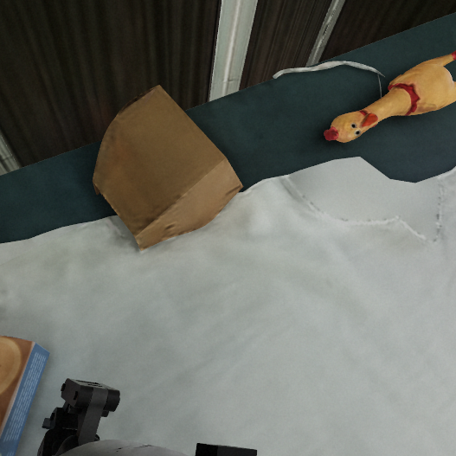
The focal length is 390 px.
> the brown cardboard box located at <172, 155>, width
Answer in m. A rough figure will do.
0.12
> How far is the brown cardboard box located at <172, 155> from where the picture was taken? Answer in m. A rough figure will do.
0.42
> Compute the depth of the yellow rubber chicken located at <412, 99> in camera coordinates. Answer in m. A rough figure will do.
0.56
